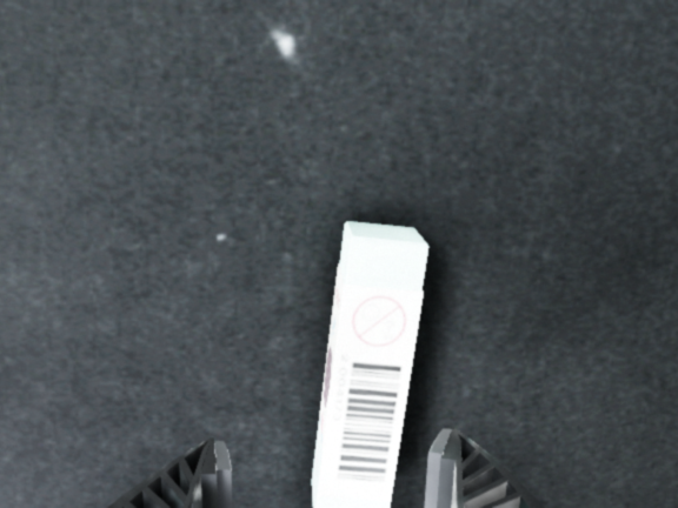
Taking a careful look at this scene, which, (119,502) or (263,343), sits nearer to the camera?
(119,502)

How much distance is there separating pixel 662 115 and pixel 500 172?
0.109 feet

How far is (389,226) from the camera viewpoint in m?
0.137

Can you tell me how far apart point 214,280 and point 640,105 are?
0.091 meters

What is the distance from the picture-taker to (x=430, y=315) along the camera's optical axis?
0.475 ft

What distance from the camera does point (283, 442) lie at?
150 mm

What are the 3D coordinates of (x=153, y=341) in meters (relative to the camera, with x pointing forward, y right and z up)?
(0.142, -0.038, -0.018)

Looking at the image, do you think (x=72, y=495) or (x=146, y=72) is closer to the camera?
(x=146, y=72)

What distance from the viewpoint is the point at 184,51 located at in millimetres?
128

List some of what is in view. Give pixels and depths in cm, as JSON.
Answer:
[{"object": "white eraser", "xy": [380, 331], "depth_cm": 12.9}]

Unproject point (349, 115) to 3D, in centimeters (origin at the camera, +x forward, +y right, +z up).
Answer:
(13.3, 0.2, 2.7)

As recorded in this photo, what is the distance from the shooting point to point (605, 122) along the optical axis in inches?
5.40

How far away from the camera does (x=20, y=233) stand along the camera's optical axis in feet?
0.440

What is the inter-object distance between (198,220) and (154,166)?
0.53 inches

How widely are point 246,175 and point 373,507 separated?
0.071 metres

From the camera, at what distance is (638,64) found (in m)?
0.135

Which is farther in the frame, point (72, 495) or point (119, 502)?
point (72, 495)

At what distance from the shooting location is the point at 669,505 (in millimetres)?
161
